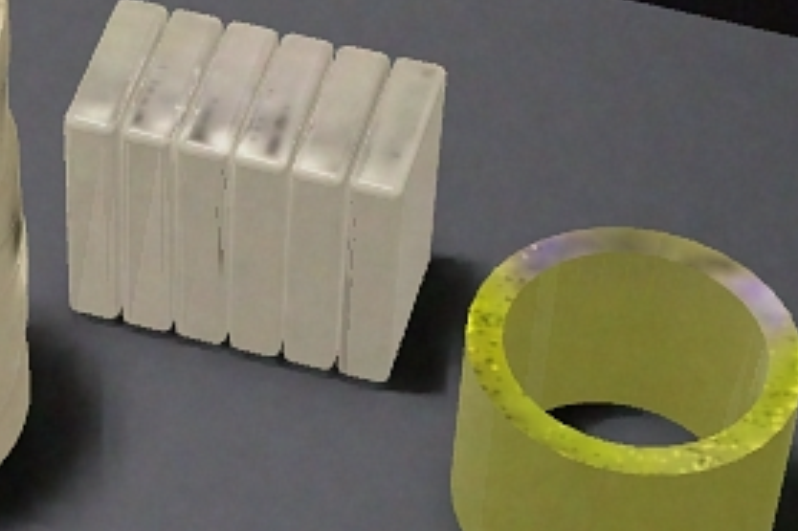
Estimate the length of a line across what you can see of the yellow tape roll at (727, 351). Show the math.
Physical size ≈ 9.4 cm
Opposite edges: (459, 406), (791, 442)
Apparent size = √((791 - 459)² + (442 - 406)²) = 334 px
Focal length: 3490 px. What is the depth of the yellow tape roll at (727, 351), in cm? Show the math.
Depth = focal length · physical size / apparent size = 3490 · 9.4 / 334 = 98.2 cm
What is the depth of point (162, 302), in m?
1.072
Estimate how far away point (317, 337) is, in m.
1.062
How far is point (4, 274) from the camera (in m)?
0.993
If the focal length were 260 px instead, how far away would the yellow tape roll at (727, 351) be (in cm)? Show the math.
Depth = focal length · physical size / apparent size = 260 · 9.4 / 334 = 7.3 cm
